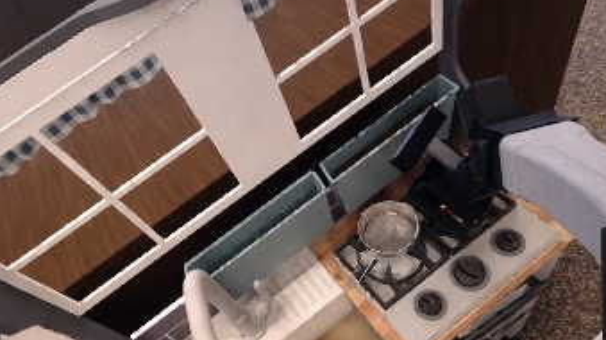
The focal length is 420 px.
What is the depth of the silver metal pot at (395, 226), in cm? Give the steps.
True span ~ 9.8 cm
Opposite edges: (357, 229), (417, 229)
Span in pixels = 417 - 357 = 60 px
Distance = focal length * true span / span in pixels = 420 * 9.8 / 60 = 68.6 cm
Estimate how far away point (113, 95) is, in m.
0.417
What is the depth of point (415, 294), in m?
0.656
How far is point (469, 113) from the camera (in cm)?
48.6
